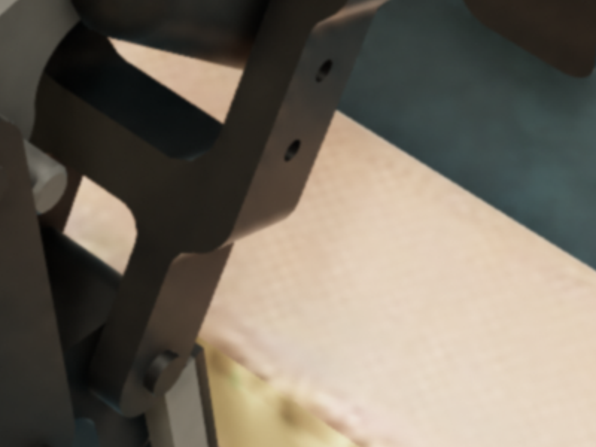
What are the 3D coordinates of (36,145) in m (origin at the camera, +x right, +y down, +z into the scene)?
(-0.026, -0.008, 0.231)

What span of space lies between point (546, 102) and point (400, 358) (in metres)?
0.068

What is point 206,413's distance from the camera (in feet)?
0.848

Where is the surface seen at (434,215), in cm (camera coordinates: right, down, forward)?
(1.8, -0.1, 30.8)

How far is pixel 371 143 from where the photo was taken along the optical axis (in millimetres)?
315

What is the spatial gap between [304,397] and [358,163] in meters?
0.037

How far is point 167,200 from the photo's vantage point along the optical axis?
22.4 centimetres

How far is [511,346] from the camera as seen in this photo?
296 millimetres

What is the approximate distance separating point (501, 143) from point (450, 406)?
0.212 feet

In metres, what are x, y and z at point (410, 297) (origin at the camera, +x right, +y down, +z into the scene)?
(0.015, 0.010, 0.301)

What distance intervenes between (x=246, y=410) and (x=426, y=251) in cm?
3.2

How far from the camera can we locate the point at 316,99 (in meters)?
0.220

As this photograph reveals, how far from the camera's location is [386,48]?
35.5cm

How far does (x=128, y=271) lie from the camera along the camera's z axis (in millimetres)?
229

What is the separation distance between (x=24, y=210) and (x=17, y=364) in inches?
0.81

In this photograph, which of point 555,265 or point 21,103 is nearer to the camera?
point 21,103

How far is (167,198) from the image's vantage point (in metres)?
0.224

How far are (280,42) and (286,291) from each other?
0.305 ft

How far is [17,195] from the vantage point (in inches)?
7.59
